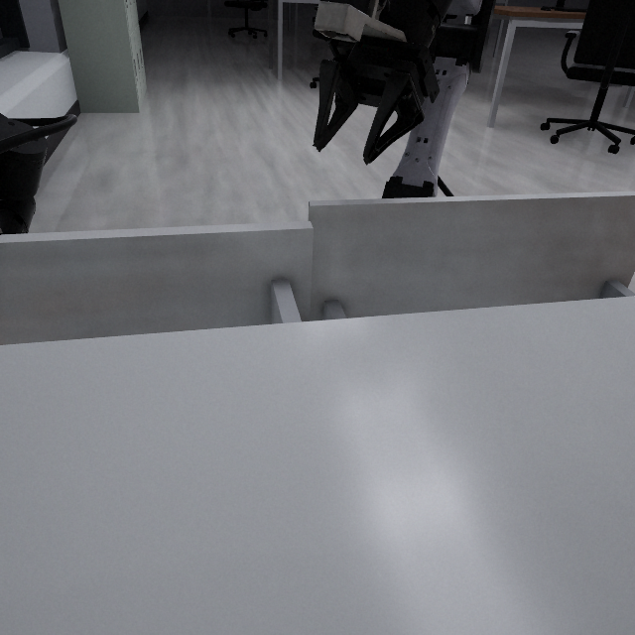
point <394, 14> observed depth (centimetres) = 48
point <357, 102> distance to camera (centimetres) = 54
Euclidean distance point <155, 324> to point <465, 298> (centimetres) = 33
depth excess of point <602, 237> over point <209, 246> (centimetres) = 15
